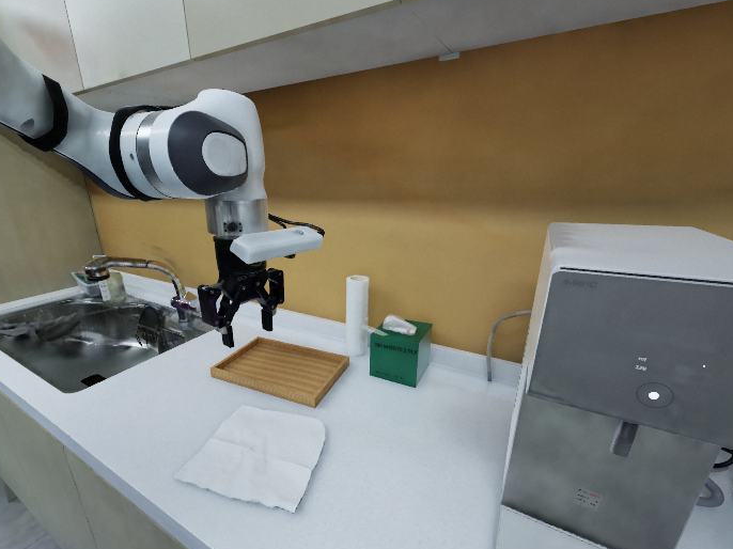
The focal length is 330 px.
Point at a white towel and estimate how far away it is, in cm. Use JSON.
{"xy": [263, 471], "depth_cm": 54.8}
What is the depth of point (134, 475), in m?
0.55
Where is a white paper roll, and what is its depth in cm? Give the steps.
Pixel: (360, 296)
Edges: (356, 356), (358, 275)
Size in the image = √((358 - 356)² + (356 - 275)²) = 81 px
Real size ≈ 22.0 cm
Distance = focal length × real size / size in the image = 330 × 22.0 / 81 = 89.6 cm
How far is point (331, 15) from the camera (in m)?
0.47
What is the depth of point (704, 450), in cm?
33.6
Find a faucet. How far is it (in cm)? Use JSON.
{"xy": [97, 275], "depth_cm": 96.1}
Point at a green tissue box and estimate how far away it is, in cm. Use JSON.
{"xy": [411, 351], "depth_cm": 74.5}
